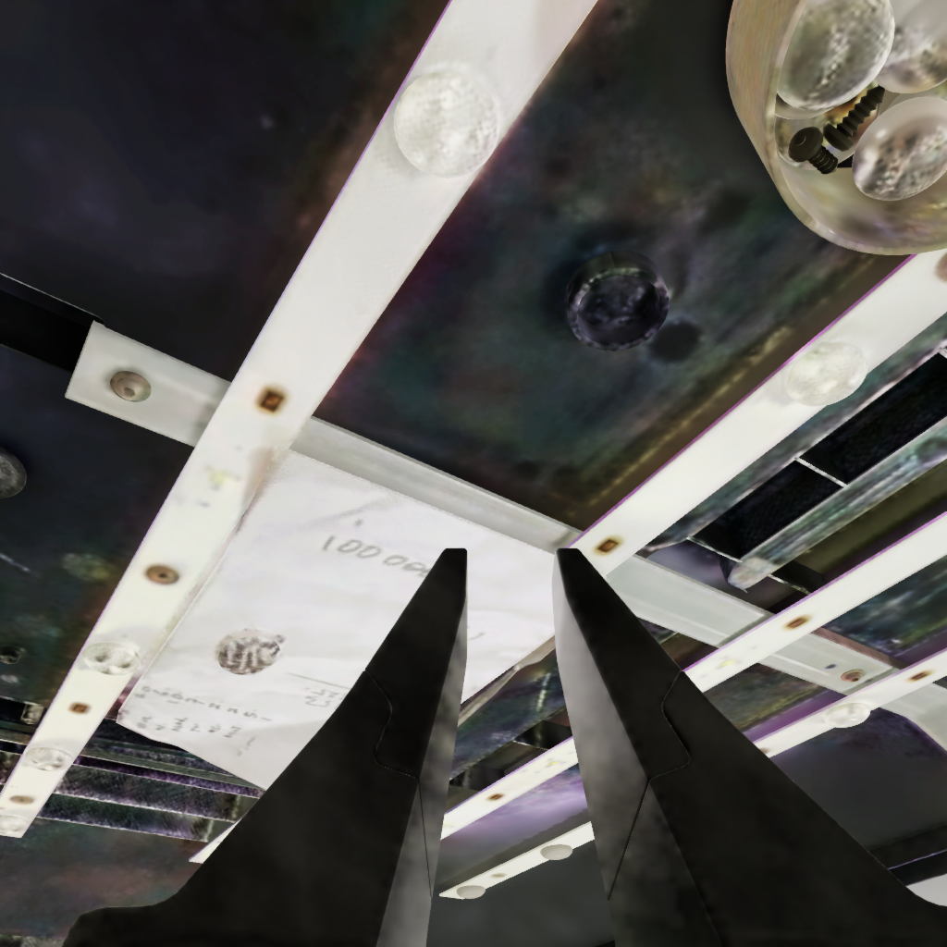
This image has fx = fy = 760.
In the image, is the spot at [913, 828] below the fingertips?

yes

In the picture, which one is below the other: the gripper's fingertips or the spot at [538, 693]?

the spot at [538, 693]

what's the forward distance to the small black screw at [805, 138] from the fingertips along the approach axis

2.8 cm

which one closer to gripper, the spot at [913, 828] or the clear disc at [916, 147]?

the clear disc at [916, 147]

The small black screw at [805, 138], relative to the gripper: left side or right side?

right

